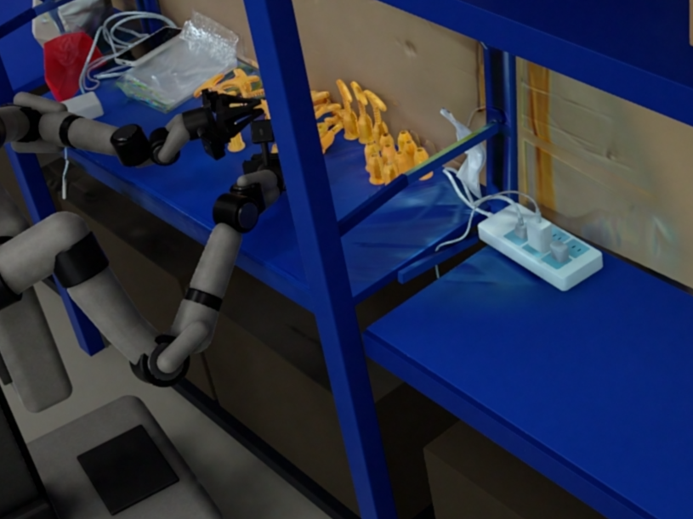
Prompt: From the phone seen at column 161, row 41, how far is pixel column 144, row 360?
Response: about 3.3 feet

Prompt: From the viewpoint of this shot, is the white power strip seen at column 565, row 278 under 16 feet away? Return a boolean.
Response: true

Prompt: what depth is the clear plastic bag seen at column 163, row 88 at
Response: about 9.4 feet

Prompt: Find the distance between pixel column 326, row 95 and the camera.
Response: about 8.8 feet

